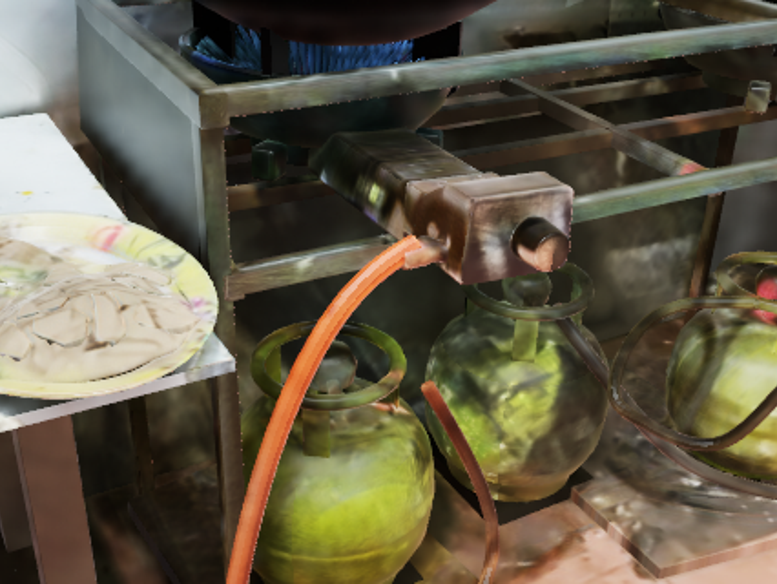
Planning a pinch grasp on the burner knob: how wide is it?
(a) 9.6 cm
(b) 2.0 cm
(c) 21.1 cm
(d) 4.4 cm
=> (d)
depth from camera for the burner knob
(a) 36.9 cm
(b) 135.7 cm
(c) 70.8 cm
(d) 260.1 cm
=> (c)
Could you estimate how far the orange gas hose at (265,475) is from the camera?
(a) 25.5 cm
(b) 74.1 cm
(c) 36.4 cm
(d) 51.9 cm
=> (b)
